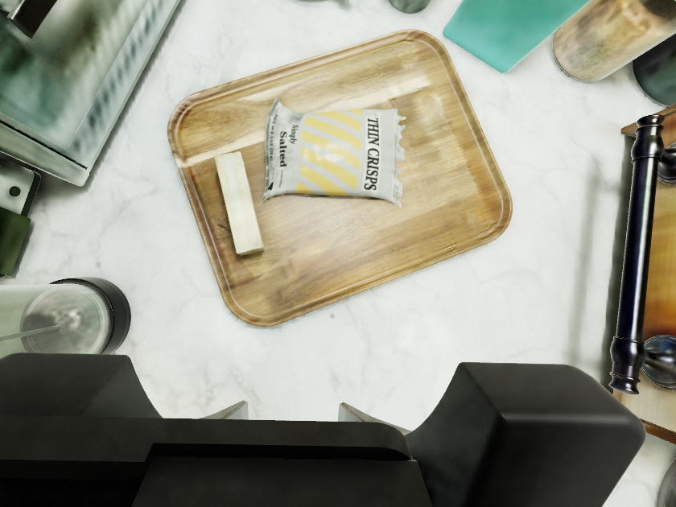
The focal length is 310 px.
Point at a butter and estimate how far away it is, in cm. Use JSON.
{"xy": [240, 183], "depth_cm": 36.0}
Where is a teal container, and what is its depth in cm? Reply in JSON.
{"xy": [510, 20], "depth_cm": 38.5}
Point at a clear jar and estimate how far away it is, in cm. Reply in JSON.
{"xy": [653, 14], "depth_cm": 35.0}
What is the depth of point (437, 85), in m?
0.430
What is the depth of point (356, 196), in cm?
40.5
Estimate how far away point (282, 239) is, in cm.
39.3
